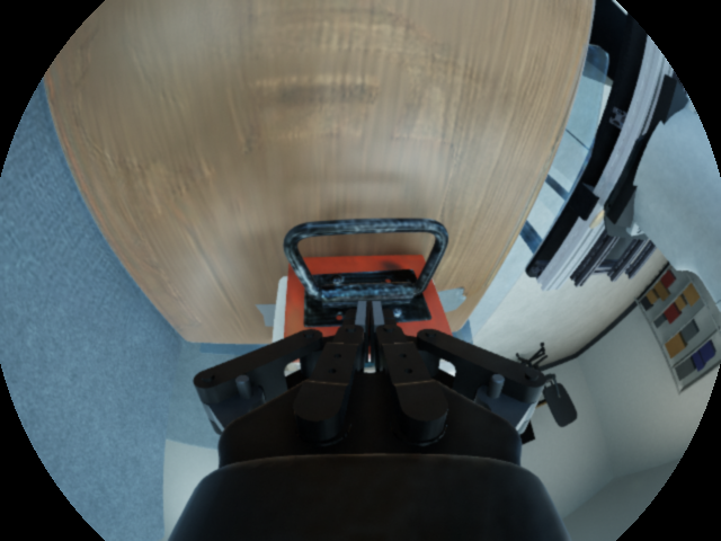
Could you check if the surface at x=170, y=53 is closer to the camera than 20 cm?
yes

what is distance of the surface at x=184, y=276 to the camera
Give it in cm. Tell me briefly.
About 20.4 cm.

Kindly provide the distance between the surface at x=366, y=197 and the surface at x=373, y=133. Give it in cm. Tell me briefly.
~4.6 cm

How far off is the surface at x=477, y=246 from whoever took this picture, in cm? Tell me briefly.
Roughly 21.6 cm from the viewpoint.

The surface at x=166, y=195 from the surface at x=470, y=23, distance, in cm? Tell me briefly.
Somewhere around 22.3 cm.

So is the surface at x=366, y=197 further from the camera than 8 cm, would you say?
yes

